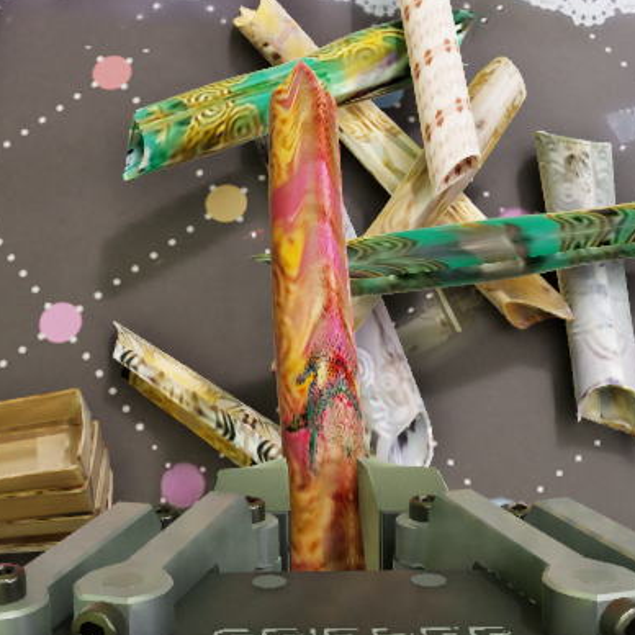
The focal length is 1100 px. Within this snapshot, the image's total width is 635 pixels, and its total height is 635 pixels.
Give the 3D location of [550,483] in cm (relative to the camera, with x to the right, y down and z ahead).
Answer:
(7.0, 5.0, 33.4)

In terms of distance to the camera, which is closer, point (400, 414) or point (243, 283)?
point (400, 414)

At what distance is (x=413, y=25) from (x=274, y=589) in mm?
245

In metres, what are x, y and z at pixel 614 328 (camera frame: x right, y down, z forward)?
(0.087, 0.003, 0.329)

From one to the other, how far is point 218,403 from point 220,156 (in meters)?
0.095

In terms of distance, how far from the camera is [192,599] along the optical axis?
0.433 feet

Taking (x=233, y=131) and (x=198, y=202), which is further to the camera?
(x=198, y=202)

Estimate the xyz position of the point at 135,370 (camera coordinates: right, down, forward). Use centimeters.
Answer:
(-5.6, 1.6, 33.5)

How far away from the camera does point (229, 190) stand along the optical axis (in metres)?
0.373

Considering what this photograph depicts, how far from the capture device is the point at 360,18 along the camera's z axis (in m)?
0.397

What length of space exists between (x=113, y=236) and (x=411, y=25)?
119 mm

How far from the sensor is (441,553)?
0.506 feet

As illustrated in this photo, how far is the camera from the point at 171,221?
1.213 feet

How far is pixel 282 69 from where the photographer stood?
1.130 ft

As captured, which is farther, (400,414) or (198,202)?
(198,202)

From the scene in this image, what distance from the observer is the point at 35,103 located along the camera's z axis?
0.388 m

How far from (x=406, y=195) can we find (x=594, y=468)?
10.0 cm

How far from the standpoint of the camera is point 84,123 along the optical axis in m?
0.385

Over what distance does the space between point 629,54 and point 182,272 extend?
172 millimetres

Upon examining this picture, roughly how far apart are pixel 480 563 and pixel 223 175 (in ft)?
0.826

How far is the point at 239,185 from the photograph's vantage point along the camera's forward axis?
37.4cm
